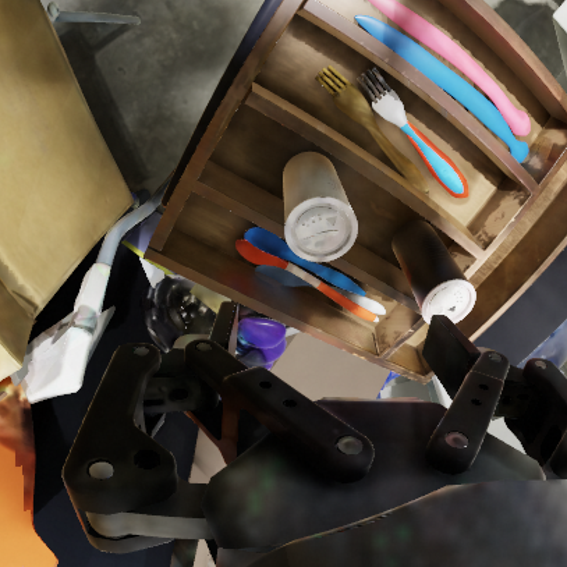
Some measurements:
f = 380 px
**Question:** Depth reading at the pink plastic knife near <452, 49>, in inches? Answer in JSON.
**Answer:** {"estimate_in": 8.5}

**Question:** How far is the dark jar near <432, 259> away from the blue spoon near <275, 243>, in inches? Answer in JSON.
**Answer:** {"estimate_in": 5.0}

**Question:** Not the pixel distance, the real one: how far is the pink plastic knife near <452, 49> from the brown wooden tray near <282, 74>, in inches? Answer in JSON.
**Answer:** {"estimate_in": 5.0}

**Question:** Give me the range from the camera to the salt container near <332, 226>. (in inches) Answer in JSON.
**Answer:** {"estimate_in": 8.3}

